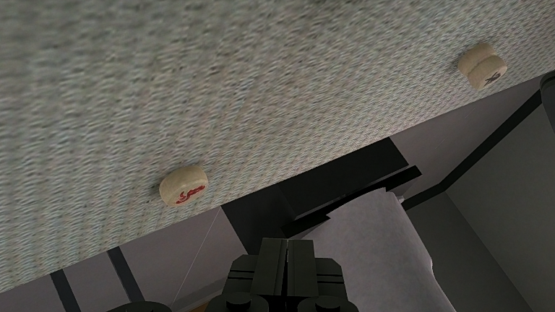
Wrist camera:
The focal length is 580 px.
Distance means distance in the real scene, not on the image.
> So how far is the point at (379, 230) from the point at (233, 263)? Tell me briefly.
Roughly 40.7 cm.
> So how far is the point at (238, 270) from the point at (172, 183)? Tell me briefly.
Roughly 15.1 cm.
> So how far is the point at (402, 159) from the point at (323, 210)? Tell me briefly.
Roughly 10.5 cm.
